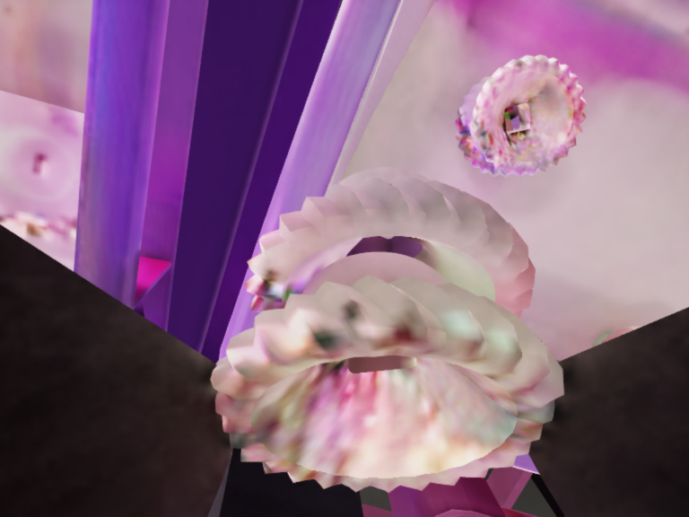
Prompt: Work out how far the point at column 19, row 226 is from the camera's viewpoint. (Unit: m) Roughly is fine. Tell me briefly.
Response: Approximately 0.24 m.

Prompt: How far away does the point at column 547, row 409 sit from the point where this was shot? (Unit: m) Roughly is fine. Tell me briefly.
Response: Around 0.07 m.

Prompt: Find which of the point at column 518, row 356 and the point at column 407, row 429 lies farther from the camera. Tell me briefly.
Response: That would be the point at column 407, row 429.

Prompt: Let me know whether the point at column 515, row 125 is farther from the camera than 0.5 m.
Response: No.

Prompt: What is the true 3D distance from the point at column 515, row 125 to the point at column 19, row 226? (Unit: m) Roughly is fine. Tell me briefly.
Response: It comes to 0.29 m.

Prompt: Which one's further back, the point at column 40, row 418 or the point at column 368, row 383? Tell me briefly.
Response: The point at column 368, row 383 is further away.

Prompt: How much distance lies between the point at column 547, row 409 and the point at column 368, row 383, point to point? (Unit: m) Roughly is fine. Tell me briefly.
Response: Straight line: 0.04 m.

Prompt: What is the distance between the point at column 407, row 429 and the point at column 40, row 418, measured point to point? (Unit: m) Roughly is fine. Tell me briefly.
Response: They're about 0.07 m apart.

